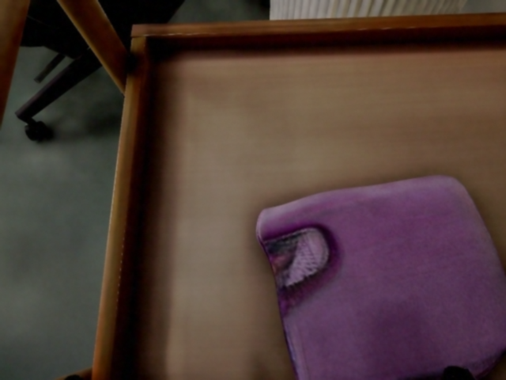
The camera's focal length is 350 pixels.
Are the gripper fingertips closer than 73 mm to pixel <390, 316>? Return a boolean. false
Estimate the left/right move needed to align the gripper with pixel <443, 189>. I need it in mm. Leave out the unit. Count left as positive. -116
which direction should the robot hand go, and how much, to face pixel <319, 20> straight on
I need it in mm. Leave out the unit. Use signs: + is left and down. (-50, -93)
how much further does the gripper need to advance to be level with pixel <443, 189>
I need it in mm. Leave out the unit. 135
how far till the fingertips are even with pixel <319, 20>
I need it in mm. Leave out the unit. 245
